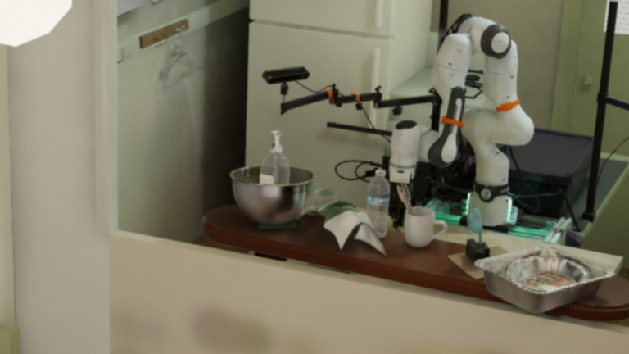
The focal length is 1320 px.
Using depth, how far is the foil tray at pixel [536, 302] from the green striped towel at pixel [340, 224]?
A) 1.19 m B) 0.66 m C) 2.14 m
Answer: B
Find the depth of the steel bowl at pixel [267, 204].
A) 1.93 m B) 0.97 m C) 3.83 m
Answer: C
Looking at this photo, is the spot at pixel [388, 54] or the foil tray at pixel [536, 302] farther from where the picture was taken?
A) the foil tray at pixel [536, 302] B) the spot at pixel [388, 54]
Answer: B
Find the distance between the green striped towel at pixel [340, 224] and the camera.
A) 3.78 m B) 7.64 m
Answer: A
The spot at pixel [469, 104] — depth?
A) 5.94 m B) 2.88 m
Answer: A
Which is the more distant of the spot at pixel [551, 171] and the blue spoon at pixel [472, 223]?
A) the spot at pixel [551, 171] B) the blue spoon at pixel [472, 223]
Answer: A
the spot at pixel [124, 56] further than 14 m from cam
A) Yes B) No
Answer: B
